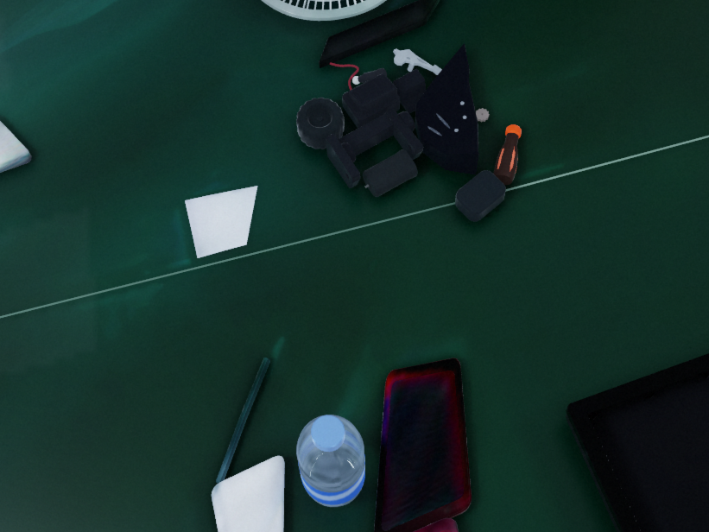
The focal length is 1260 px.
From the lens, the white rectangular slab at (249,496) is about 1.34m away.
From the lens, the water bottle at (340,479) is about 1.23m away.
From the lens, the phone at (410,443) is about 1.36m away.
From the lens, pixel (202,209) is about 1.49m away.
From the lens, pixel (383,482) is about 1.35m away.
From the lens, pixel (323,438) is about 1.18m away.
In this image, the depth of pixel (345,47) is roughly 1.56m.
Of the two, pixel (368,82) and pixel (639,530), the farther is pixel (368,82).
